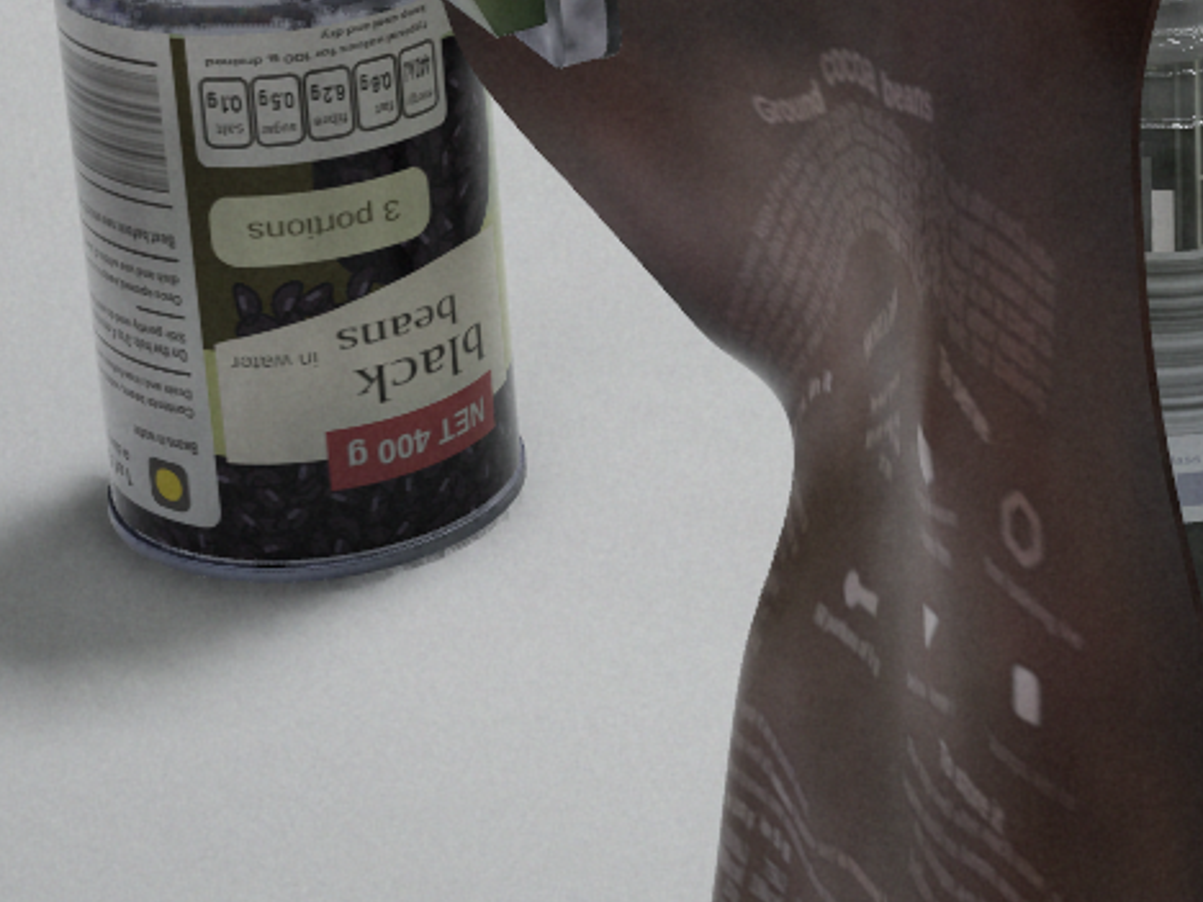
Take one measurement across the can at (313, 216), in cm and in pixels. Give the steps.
Actual span ≈ 7.1 cm
Opposite edges: (82, 242), (500, 196)
Span in pixels = √((500 − 82)² + (242 − 196)²) = 421 px
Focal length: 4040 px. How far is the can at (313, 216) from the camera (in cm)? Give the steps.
Depth = focal length × actual span / span in pixels = 4040 × 7.1 / 421 = 68.1 cm
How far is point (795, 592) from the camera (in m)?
0.470
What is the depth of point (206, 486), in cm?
69.2
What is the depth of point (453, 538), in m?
0.705
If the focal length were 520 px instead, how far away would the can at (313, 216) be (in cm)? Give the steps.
Depth = focal length × actual span / span in pixels = 520 × 7.1 / 421 = 8.8 cm
